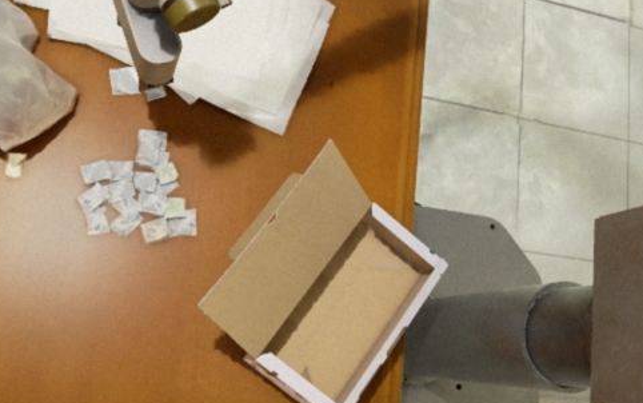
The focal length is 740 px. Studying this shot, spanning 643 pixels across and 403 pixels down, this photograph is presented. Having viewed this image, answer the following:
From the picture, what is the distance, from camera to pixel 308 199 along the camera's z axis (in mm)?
970

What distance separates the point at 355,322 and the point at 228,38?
474 millimetres

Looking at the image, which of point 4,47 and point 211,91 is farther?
point 211,91

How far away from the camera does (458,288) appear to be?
1.610 metres

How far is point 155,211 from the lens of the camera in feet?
3.549

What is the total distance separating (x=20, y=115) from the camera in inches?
39.18

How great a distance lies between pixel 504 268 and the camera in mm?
1649

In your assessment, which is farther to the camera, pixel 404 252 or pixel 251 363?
pixel 404 252

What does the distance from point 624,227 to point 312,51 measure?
58.9cm

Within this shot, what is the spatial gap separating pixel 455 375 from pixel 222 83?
627 mm

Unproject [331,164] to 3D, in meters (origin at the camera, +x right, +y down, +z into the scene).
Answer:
(0.014, -0.049, 0.986)

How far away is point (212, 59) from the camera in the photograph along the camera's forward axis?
1132mm

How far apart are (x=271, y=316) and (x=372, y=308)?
21.3cm

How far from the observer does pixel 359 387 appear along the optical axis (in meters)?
1.009

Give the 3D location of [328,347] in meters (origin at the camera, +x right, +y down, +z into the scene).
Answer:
(0.012, 0.219, 1.110)

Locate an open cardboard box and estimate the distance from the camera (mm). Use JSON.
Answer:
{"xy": [342, 267], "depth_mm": 1140}

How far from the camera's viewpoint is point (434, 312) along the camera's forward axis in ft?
4.327
